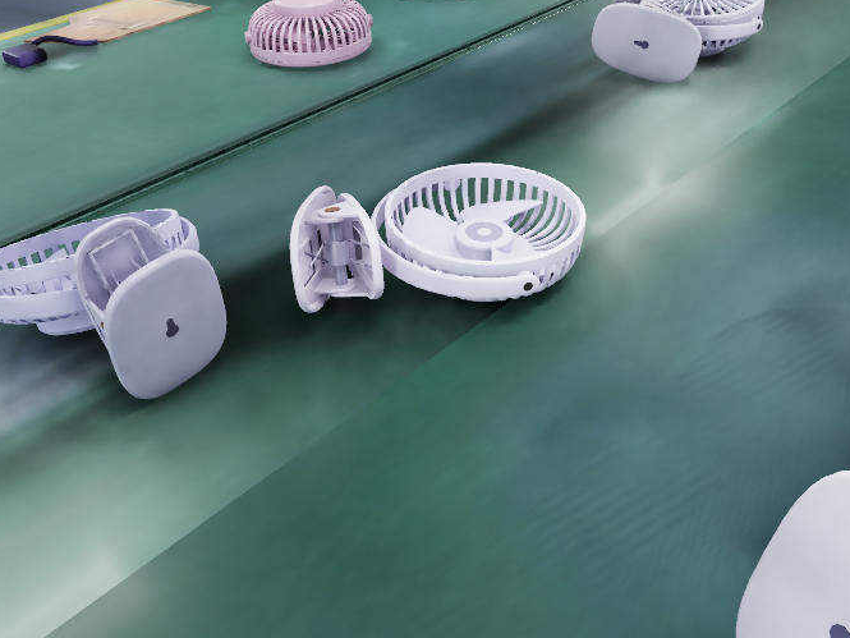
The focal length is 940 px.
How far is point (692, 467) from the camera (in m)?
0.51
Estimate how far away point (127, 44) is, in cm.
112.5
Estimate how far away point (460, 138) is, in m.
0.88
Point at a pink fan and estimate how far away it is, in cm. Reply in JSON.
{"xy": [325, 12], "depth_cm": 103.6}
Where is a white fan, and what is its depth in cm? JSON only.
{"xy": [150, 320], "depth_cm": 53.2}
